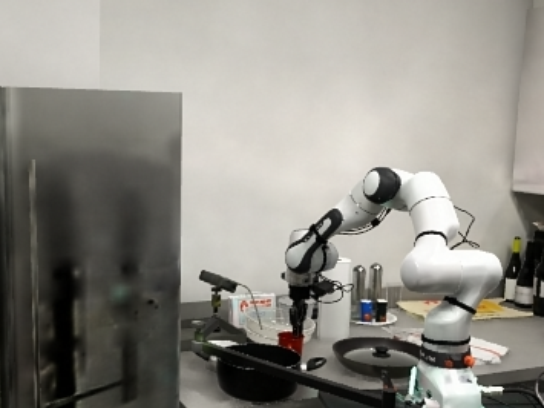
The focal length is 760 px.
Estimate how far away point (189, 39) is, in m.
2.727
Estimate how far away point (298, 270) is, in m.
2.339
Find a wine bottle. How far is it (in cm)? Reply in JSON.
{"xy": [511, 278], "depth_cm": 333.4}
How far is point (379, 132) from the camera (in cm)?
307.8
